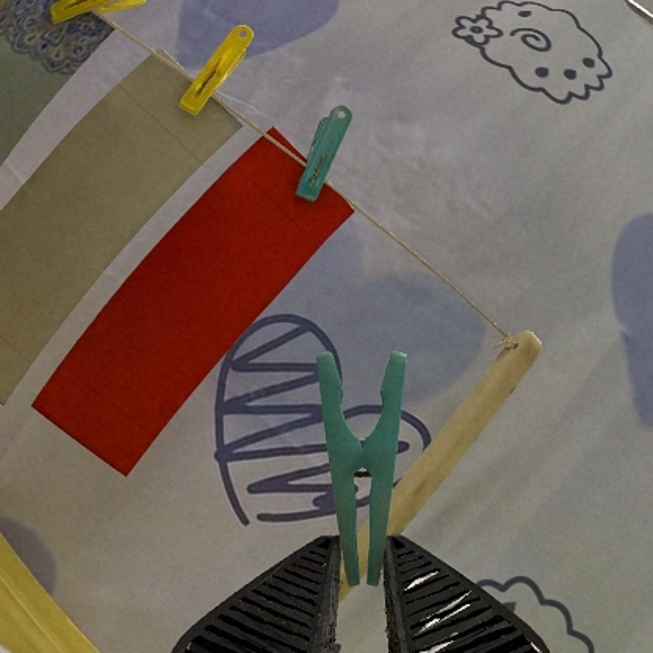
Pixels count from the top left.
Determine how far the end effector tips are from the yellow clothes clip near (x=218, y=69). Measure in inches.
Measured from the fingertips, the yellow clothes clip near (x=218, y=69) is 9.6 in away.
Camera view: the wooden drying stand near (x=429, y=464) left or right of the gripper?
Aligning the TCP with the wooden drying stand near (x=429, y=464) requires a shift to the right.
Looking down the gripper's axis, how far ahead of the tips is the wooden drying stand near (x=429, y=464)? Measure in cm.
The wooden drying stand near (x=429, y=464) lies ahead of the gripper tips, along the gripper axis, by 17.6 cm.
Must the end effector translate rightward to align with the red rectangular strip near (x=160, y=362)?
No
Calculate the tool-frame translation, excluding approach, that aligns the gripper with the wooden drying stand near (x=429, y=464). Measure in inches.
The alignment correction needed for the wooden drying stand near (x=429, y=464) in gripper coordinates is 1.7 in to the right and 3.8 in down.
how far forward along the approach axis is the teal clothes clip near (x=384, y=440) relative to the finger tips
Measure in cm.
The forward offset of the teal clothes clip near (x=384, y=440) from the gripper's fingertips along the gripper's pointing direction is 0.7 cm.
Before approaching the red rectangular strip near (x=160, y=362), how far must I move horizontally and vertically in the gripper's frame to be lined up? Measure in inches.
The in-plane displacement from the gripper axis to the red rectangular strip near (x=160, y=362) amounts to 4.4 in to the left and 0.4 in down.
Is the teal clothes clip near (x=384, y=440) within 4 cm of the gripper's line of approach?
Yes
